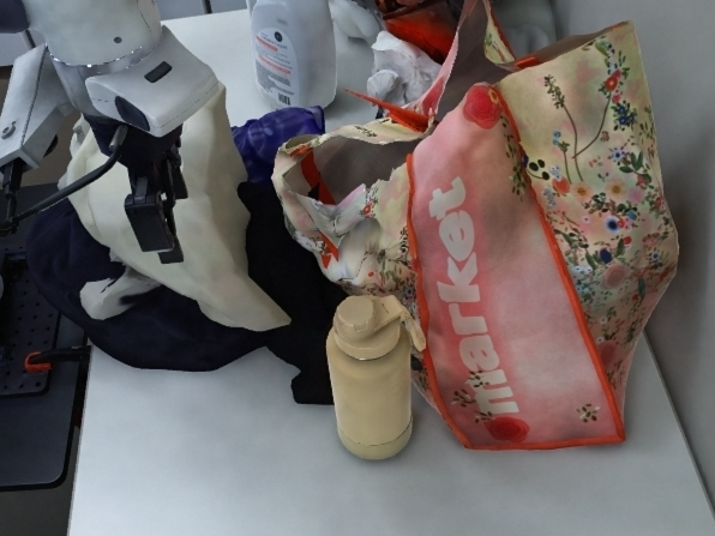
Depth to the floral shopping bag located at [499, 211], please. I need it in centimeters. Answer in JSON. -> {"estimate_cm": 86}
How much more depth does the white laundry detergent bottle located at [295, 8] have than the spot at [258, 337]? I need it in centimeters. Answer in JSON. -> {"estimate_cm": 17}
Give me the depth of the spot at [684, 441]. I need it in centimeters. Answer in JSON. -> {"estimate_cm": 98}
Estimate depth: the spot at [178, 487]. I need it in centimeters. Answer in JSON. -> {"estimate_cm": 97}
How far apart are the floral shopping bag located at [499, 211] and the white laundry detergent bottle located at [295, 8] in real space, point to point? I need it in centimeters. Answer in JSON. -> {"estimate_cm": 57}
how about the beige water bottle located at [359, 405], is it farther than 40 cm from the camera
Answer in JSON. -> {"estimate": true}
